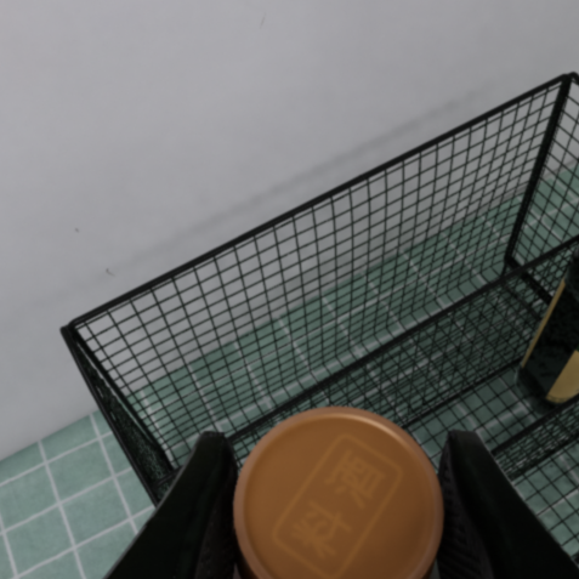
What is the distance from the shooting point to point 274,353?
59.2 cm

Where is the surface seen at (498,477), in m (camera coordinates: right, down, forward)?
(0.032, 0.029, 0.096)

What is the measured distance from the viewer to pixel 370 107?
469 mm

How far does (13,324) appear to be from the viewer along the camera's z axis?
44.7 centimetres

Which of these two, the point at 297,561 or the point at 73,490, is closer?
the point at 297,561

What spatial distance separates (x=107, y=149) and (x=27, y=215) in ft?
0.201

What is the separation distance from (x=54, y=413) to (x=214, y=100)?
305 millimetres

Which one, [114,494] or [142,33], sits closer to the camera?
[142,33]

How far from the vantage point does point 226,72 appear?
0.385 m

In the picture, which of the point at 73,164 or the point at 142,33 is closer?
the point at 142,33

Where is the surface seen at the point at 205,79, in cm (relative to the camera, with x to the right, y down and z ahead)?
(-4.8, -12.1, 38.1)

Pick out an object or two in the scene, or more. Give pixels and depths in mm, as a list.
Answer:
- cooking wine bottle [311, 497]: 98 mm

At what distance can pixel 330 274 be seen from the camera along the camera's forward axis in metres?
0.610

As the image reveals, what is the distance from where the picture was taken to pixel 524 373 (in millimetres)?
484

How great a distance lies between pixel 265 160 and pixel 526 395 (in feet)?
0.877

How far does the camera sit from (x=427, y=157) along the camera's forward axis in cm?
55.0

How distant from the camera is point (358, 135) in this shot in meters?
0.484

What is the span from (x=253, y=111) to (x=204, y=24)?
2.78 inches
